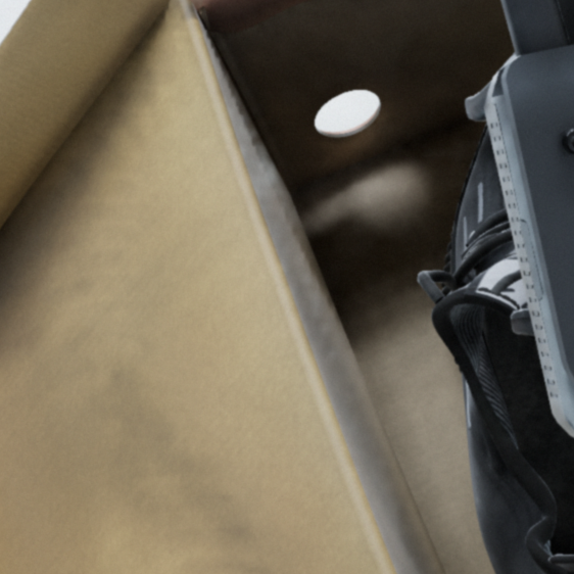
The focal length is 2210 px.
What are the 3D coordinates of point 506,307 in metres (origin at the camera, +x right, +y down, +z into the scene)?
(0.064, 0.006, 0.640)

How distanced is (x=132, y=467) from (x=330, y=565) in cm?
11.1

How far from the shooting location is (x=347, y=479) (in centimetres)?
62.1

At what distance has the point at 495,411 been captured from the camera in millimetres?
716

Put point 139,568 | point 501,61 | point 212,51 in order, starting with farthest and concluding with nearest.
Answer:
point 501,61, point 212,51, point 139,568

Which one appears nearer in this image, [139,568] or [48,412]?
[139,568]

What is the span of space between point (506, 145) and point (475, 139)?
0.363 m

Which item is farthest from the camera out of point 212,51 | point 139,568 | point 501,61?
point 501,61

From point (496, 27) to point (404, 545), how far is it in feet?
0.735

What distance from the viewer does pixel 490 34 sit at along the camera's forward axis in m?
0.805

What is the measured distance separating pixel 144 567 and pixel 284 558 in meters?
0.072

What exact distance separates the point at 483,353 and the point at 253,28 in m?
0.140

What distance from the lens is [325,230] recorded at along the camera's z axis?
2.721 feet

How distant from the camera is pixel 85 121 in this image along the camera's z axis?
2.554 ft

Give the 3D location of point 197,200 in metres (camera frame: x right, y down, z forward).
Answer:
(-0.029, -0.028, 0.710)

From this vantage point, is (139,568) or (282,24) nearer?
(139,568)

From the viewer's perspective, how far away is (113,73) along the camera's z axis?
2.522ft

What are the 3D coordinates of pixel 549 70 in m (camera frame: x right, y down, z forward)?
(0.055, -0.045, 0.461)

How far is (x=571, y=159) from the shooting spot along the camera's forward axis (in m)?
0.461

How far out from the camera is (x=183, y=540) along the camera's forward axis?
676 mm

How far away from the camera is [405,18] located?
2.589 feet

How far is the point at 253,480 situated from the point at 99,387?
0.321 ft
